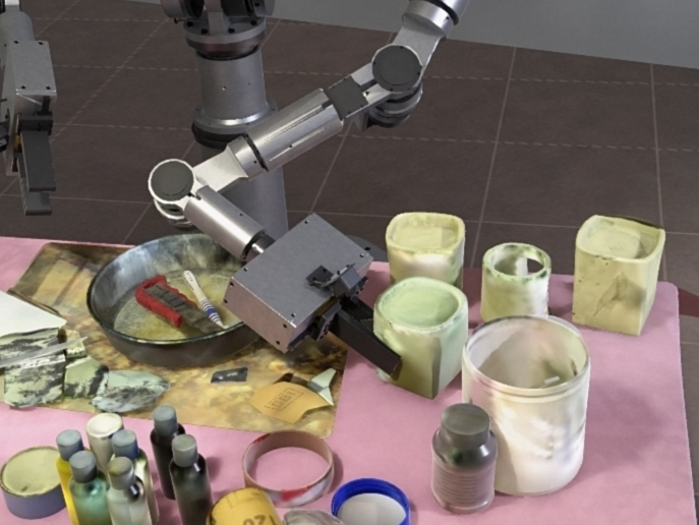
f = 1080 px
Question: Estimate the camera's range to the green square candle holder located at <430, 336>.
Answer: 103.0 centimeters

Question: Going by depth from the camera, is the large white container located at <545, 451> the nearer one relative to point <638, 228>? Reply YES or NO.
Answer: YES

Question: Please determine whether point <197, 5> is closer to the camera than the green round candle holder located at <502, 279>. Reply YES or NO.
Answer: NO

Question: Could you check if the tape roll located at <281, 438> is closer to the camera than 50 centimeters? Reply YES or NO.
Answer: NO

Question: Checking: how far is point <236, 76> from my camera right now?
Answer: 163.4 centimeters

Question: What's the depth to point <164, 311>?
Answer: 117.6 centimeters

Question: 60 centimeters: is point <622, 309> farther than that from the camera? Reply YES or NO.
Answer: YES

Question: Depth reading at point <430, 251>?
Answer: 114.8 centimeters

